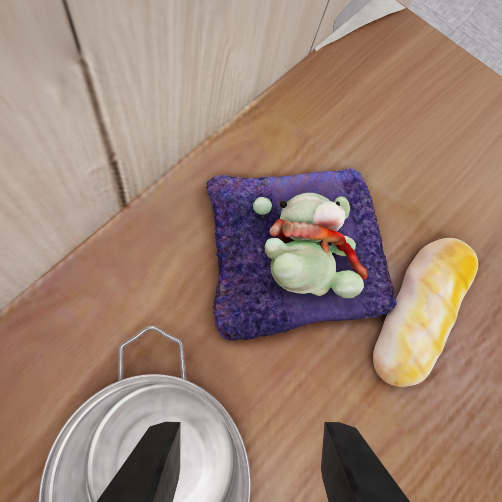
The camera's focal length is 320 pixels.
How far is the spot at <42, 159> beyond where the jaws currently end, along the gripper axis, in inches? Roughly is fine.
About 2 in along the axis.
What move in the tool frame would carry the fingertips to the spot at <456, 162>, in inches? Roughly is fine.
Move 6 in to the right, 4 in up and 6 in forward.
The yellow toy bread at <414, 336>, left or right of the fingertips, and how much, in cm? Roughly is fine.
Probably 9 cm to the right.
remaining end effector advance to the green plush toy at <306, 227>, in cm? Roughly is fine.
Around 7 cm to go.
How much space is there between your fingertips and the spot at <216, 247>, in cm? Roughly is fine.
It's 12 cm.
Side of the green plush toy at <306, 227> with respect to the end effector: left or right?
Going by the photo, right.
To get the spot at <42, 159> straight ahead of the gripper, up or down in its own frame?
For pointing at the spot at <42, 159>, the required vertical shift in the gripper's frame is up.
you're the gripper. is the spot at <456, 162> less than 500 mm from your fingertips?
Yes.
